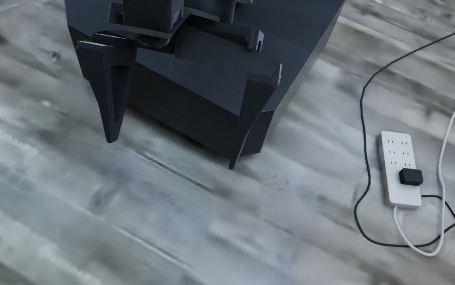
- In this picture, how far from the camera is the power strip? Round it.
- roughly 1.2 m
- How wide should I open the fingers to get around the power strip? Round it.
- roughly 0.1 m
